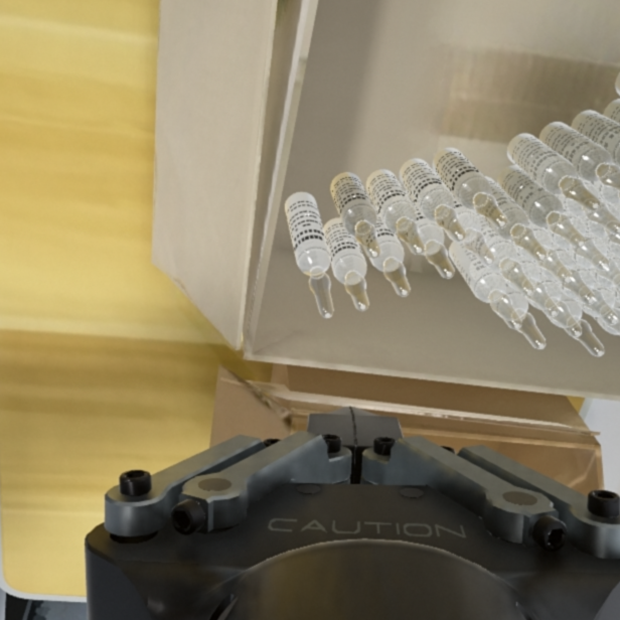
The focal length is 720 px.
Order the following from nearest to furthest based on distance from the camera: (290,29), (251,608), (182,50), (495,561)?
(251,608)
(495,561)
(290,29)
(182,50)

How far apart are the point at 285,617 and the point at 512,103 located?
361mm

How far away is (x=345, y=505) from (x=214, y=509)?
27 mm

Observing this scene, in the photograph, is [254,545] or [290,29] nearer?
[254,545]

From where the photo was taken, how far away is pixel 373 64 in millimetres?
373

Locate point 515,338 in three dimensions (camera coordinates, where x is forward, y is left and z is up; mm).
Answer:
(377, -108, -15)

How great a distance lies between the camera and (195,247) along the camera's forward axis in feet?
1.075

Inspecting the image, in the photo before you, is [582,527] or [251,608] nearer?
[251,608]

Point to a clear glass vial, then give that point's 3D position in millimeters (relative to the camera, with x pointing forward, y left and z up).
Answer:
(310, 253), at (358, 0, 28)

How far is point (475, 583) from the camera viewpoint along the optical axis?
88 mm

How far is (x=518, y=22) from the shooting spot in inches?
14.55

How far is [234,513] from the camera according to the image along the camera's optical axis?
0.121 m

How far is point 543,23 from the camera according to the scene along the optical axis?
0.371m

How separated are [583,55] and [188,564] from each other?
36.0 centimetres

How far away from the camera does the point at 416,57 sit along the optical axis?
0.373 meters

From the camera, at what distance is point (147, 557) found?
0.113m

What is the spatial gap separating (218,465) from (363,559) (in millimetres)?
54

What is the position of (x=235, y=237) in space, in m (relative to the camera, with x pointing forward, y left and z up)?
(0.290, 0.030, 0.029)
